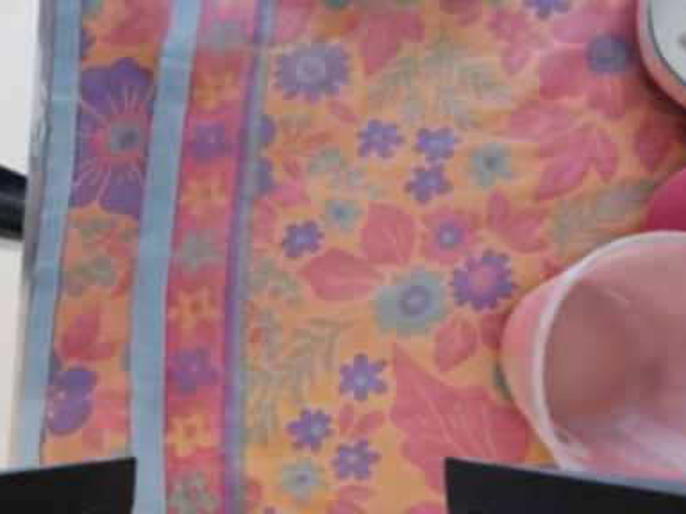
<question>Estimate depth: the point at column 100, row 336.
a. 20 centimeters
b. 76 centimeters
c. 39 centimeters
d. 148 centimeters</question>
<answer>a. 20 centimeters</answer>
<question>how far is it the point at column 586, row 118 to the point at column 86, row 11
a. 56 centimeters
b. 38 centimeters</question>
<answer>b. 38 centimeters</answer>
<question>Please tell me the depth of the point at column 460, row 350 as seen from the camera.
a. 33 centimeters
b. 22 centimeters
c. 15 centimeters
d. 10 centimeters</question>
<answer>b. 22 centimeters</answer>
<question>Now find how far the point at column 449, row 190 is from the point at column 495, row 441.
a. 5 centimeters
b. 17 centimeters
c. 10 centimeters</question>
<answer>b. 17 centimeters</answer>
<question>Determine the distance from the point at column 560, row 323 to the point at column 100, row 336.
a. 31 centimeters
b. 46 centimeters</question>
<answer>a. 31 centimeters</answer>
